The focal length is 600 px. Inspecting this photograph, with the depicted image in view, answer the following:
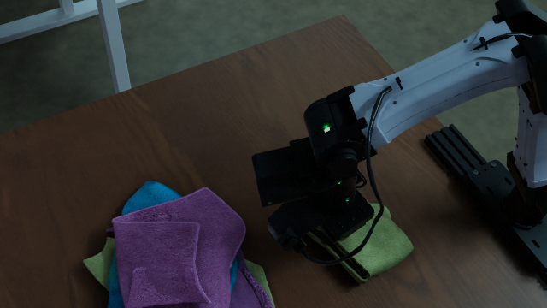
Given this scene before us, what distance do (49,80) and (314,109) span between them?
5.353 ft

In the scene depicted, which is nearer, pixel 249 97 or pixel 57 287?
pixel 57 287

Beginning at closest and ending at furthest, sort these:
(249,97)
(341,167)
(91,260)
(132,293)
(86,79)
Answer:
1. (341,167)
2. (132,293)
3. (91,260)
4. (249,97)
5. (86,79)

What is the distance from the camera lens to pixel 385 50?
2.291 m

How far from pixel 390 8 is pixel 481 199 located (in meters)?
1.575

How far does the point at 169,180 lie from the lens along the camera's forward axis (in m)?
1.009

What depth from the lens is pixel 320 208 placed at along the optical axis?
0.806m

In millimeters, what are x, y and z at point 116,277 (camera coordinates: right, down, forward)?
(-221, 174, 854)

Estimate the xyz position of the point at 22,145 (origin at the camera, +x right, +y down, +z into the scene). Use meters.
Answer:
(-0.426, -0.014, 1.027)

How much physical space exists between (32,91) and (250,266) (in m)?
1.432

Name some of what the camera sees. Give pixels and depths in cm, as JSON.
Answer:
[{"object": "purple cloth", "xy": [174, 249], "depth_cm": 84.2}, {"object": "green cloth", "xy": [99, 271], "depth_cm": 87.2}]

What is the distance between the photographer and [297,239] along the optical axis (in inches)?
31.05

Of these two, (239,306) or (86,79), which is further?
(86,79)

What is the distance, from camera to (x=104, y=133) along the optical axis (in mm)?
1056

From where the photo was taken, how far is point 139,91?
43.99 inches

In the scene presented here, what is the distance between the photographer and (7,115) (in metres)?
1.983

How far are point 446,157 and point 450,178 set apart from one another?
0.036 m

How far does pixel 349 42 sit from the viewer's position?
123.4cm
